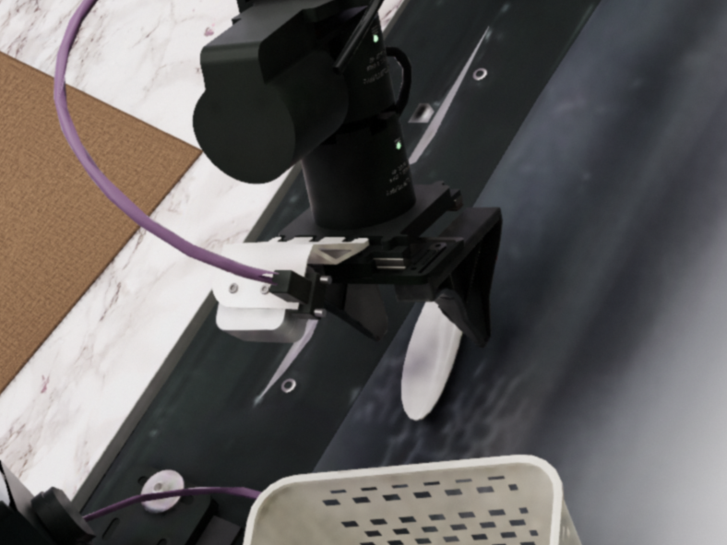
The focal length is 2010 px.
the white basket near (x=298, y=539) depth (from camera) (cm)	106
the spot at (x=218, y=462) camera depth (cm)	120
lens-to-white crescent near (x=422, y=390) distance (cm)	115
camera range to the spot at (x=505, y=166) (cm)	124
range to the spot at (x=611, y=444) (cm)	110
distance from the white crescent near (x=422, y=390) to the spot at (x=621, y=322) (cm)	12
